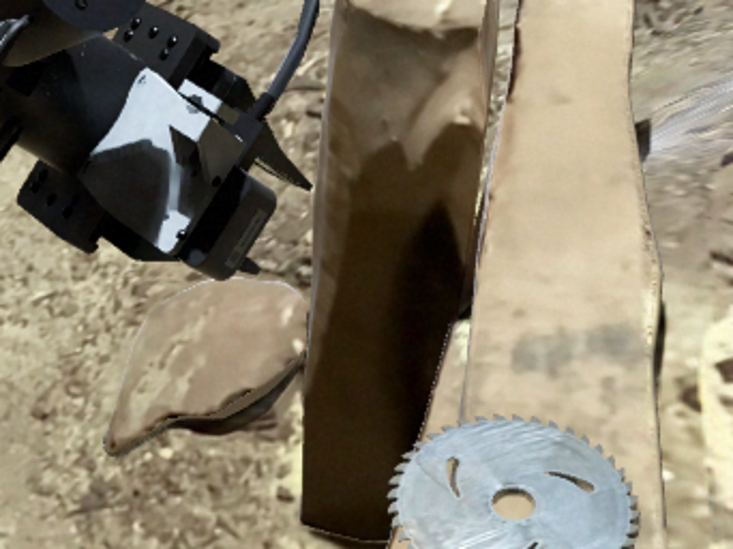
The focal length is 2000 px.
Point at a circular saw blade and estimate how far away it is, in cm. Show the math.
Location: (459, 539)
Edges: (387, 508), (630, 508)
Apparent size = 630 - 387 = 243 px
Real size ~ 11.0 cm
Depth = focal length * real size / apparent size = 2000 * 11.0 / 243 = 90.5 cm
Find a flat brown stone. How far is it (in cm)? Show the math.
Location: (181, 348)
Edges: (120, 382), (306, 317)
Apparent size = sqrt((306 - 120)**2 + (382 - 317)**2) = 197 px
Real size ~ 15.8 cm
Depth = focal length * real size / apparent size = 2000 * 15.8 / 197 = 160.4 cm
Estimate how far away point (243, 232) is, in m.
0.762
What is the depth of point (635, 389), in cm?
96.7
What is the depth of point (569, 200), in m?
1.074
